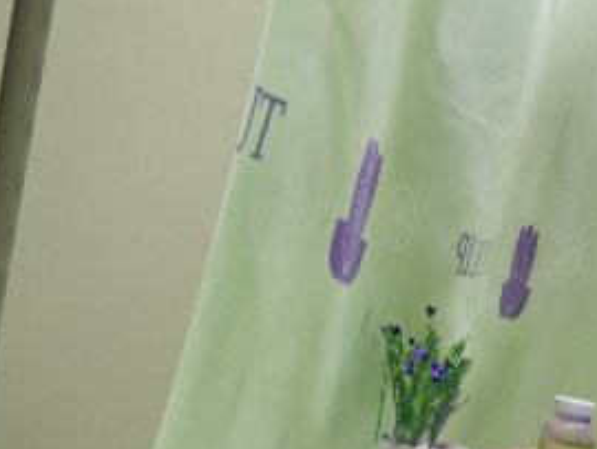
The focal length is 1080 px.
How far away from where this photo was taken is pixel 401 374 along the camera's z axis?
106.1cm

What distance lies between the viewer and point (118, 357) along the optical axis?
2.385 meters

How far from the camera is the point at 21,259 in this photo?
206.8 cm

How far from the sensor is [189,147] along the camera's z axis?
2.515m

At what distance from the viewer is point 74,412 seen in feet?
7.459

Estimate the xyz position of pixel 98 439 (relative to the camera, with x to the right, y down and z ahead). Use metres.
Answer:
(-0.442, 0.474, 2.362)

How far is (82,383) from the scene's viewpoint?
2.287m

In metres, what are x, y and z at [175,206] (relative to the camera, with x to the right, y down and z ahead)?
(-0.283, -0.039, 2.501)

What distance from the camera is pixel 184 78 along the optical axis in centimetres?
246.2

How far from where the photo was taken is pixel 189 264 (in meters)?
2.584

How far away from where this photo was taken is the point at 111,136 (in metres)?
2.259

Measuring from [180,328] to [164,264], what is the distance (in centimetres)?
18.6

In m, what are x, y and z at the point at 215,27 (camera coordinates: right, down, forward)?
(-0.192, -0.455, 2.543)
